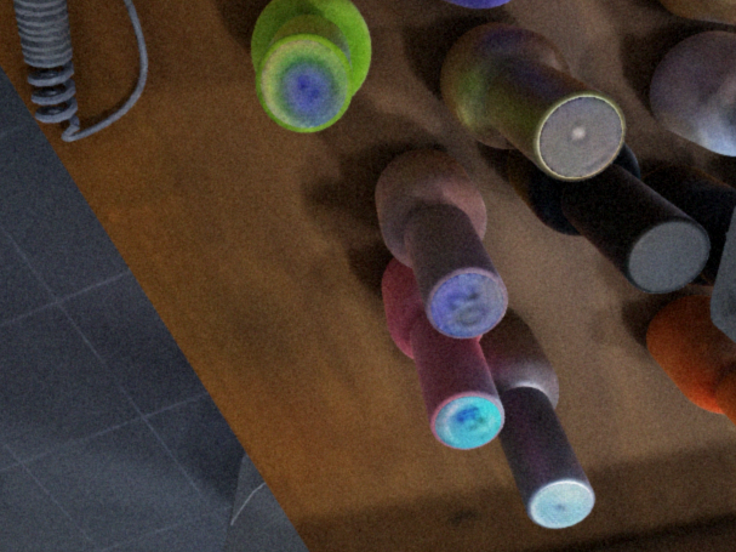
**does the camera sit more than 9.6 cm from the pale nail polish bottle seen at (x=709, y=103)
Yes or no?**
Yes

**closer one? the spot at pixel (x=222, y=199) / the spot at pixel (x=32, y=548)**
The spot at pixel (x=222, y=199)

**Can you estimate how far the pale nail polish bottle seen at (x=709, y=103) is from the spot at pixel (x=222, y=199)? (Unit: cm)**
14.6 cm

**How far is it from the spot at pixel (x=29, y=383) over to the spot at pixel (x=450, y=79)? (Unit: cm)**
131.0 cm

**What's the distance to the spot at pixel (x=143, y=11) from the camera position? (Unit: cm)**
17.1 cm

**Of the spot at pixel (x=450, y=79) and the spot at pixel (x=60, y=477), which is a longer way from the camera?**
The spot at pixel (x=60, y=477)

**So how far is the spot at pixel (x=644, y=353) from the spot at pixel (x=32, y=548)? (Unit: cm)**
163.7 cm

**What's the depth of the spot at pixel (x=644, y=353) in this frame? (Unit: cm)**
23.9 cm

